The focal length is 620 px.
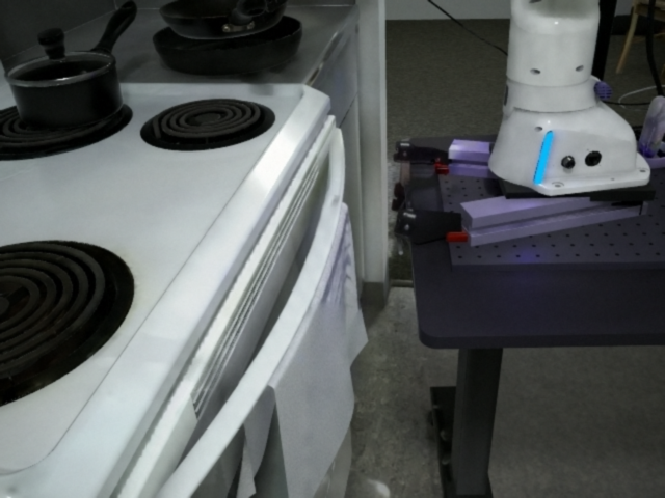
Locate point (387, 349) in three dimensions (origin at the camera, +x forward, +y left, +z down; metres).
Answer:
(1.806, -0.159, 0.292)

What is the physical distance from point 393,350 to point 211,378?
4.298ft

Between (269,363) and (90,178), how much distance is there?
1.176 ft

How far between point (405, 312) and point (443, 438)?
588mm

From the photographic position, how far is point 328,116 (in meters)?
0.98

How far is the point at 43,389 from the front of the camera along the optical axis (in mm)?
450

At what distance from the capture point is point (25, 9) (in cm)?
127.1

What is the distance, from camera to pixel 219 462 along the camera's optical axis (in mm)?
567

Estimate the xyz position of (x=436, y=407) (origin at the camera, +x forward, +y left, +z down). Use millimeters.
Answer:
(1478, -249, 378)

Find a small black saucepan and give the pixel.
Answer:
(88, 100)

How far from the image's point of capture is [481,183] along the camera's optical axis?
39.87 inches

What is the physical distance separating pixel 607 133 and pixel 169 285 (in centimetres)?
62.0

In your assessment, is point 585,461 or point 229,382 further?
point 585,461

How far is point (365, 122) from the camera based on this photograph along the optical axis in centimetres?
164.6

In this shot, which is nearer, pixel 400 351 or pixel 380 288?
pixel 400 351

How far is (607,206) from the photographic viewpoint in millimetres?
886

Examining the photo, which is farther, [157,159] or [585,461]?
[585,461]

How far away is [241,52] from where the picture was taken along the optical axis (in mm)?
1023
